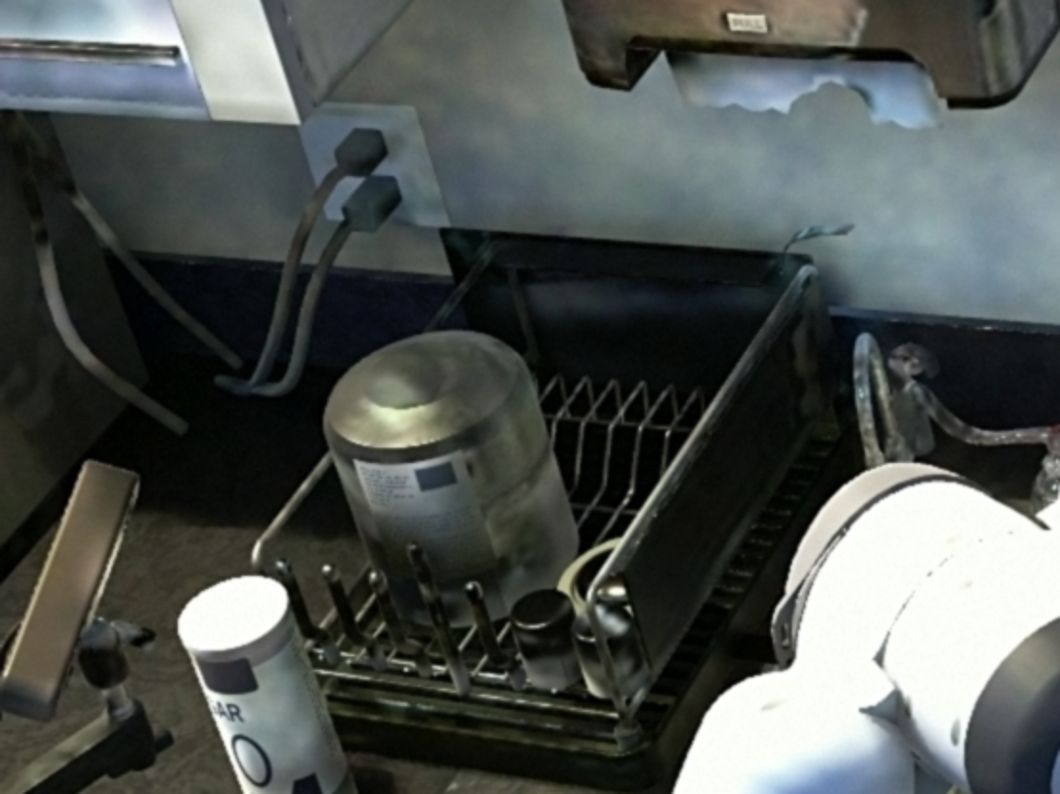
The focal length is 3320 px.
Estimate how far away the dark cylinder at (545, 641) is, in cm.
224.6
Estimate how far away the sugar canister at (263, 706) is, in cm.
222.3
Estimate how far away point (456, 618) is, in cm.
234.7
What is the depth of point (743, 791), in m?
1.36
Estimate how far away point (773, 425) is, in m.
2.39
